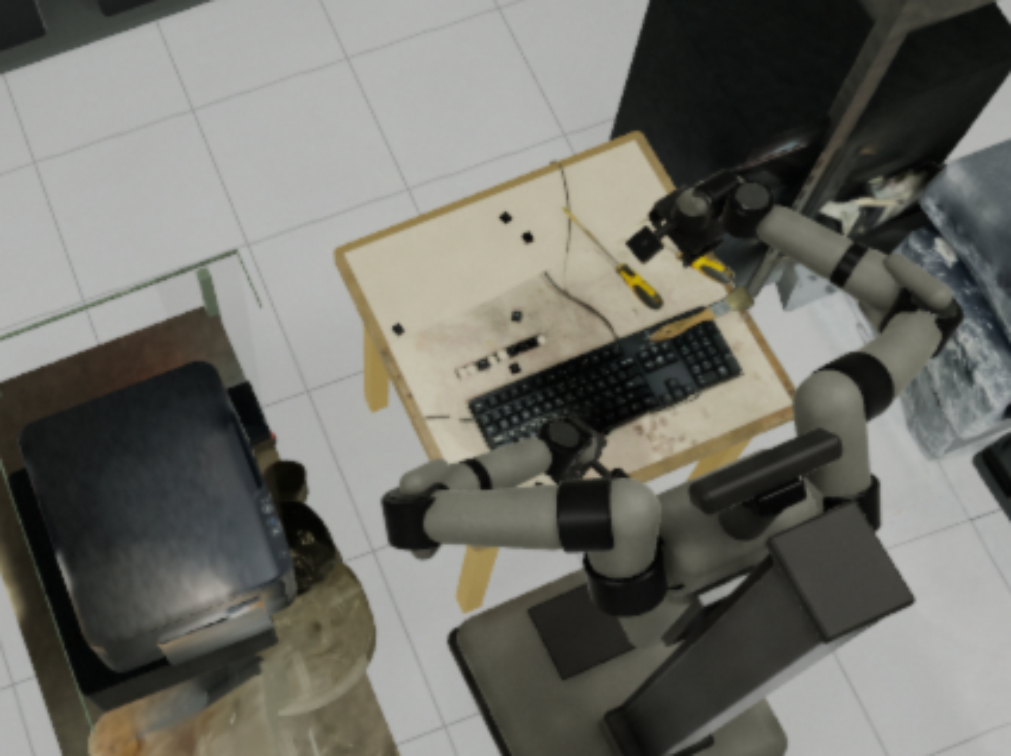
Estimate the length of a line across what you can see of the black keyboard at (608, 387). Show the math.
Actual span ≈ 43.7 cm
Endpoints: (483, 438), (725, 340)
Span in the image = √((725 - 483)² + (438 - 340)²) = 261 px
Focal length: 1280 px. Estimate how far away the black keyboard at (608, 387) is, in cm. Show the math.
Depth = focal length × actual span / span in the image = 1280 × 43.7 / 261 = 214.3 cm
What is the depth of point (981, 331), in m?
2.399
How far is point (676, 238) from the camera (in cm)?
197.1
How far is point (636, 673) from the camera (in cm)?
237.5
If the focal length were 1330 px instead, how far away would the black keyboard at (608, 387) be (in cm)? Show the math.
Depth = focal length × actual span / span in the image = 1330 × 43.7 / 261 = 222.7 cm
